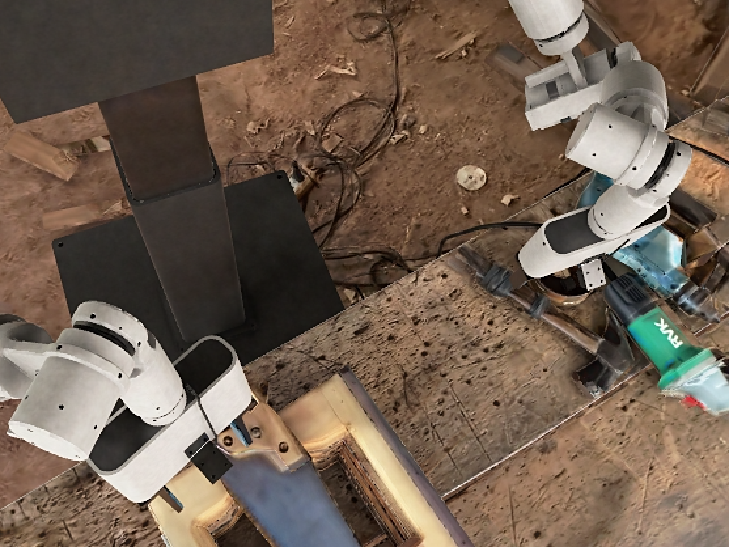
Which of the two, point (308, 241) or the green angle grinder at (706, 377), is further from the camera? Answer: Point (308, 241).
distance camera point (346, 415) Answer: Roughly 0.943 m.
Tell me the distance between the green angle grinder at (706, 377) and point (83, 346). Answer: Roughly 0.881 m.
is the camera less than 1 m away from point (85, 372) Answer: Yes.
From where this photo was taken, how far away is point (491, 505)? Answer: Roughly 1.028 m.
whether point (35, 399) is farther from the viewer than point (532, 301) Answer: No.
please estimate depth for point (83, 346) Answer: Roughly 0.518 m.
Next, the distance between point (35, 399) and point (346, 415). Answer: Roughly 0.499 m.
